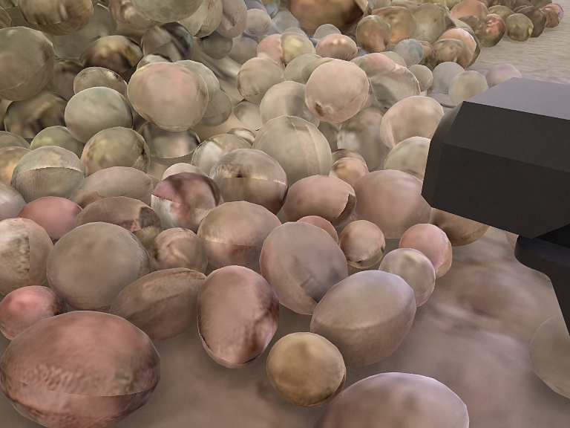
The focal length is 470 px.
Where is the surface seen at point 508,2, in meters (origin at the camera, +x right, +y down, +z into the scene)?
(0.558, -0.527, 1.162)

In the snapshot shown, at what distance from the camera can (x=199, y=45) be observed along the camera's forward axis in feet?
1.627

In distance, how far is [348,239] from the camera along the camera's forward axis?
27.7 cm

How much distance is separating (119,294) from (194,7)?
0.844 ft

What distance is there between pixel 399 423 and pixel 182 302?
11.0 cm

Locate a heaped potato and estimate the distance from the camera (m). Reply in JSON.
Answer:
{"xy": [175, 97], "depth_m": 0.341}

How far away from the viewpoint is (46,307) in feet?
0.711

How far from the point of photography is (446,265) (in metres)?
0.265

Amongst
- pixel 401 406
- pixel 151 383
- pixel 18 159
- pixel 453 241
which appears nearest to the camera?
pixel 401 406

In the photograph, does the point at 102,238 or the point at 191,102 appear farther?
the point at 191,102

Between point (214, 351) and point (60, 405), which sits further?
point (214, 351)

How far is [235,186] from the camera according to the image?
0.289m

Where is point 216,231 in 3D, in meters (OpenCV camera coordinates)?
(-0.037, 0.009, 0.252)

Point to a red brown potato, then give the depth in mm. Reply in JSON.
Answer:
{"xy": [53, 388], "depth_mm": 163}

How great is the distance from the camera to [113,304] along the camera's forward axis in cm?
21.3

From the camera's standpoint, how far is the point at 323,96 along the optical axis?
0.339 m

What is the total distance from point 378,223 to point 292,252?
0.292ft

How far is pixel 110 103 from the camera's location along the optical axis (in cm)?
37.0

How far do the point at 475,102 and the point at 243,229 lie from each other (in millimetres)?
154
